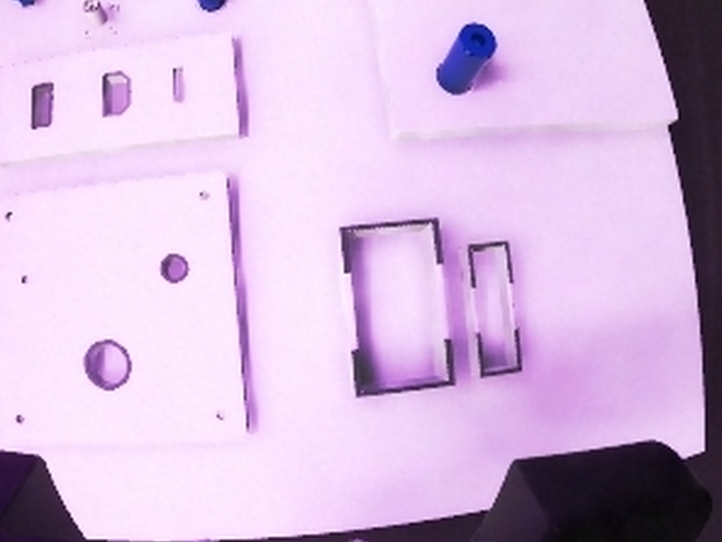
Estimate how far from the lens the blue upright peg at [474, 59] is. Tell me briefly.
20.7 cm or so.
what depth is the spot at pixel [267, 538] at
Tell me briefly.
It's roughly 23.2 cm from the lens.
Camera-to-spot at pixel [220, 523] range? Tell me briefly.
About 22.5 cm.
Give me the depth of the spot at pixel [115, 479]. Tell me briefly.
Roughly 22.1 cm from the viewpoint.
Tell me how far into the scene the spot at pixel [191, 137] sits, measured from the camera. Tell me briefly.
The camera is 22.9 cm from the spot at pixel [191, 137].
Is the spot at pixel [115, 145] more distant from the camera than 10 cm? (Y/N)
Y.
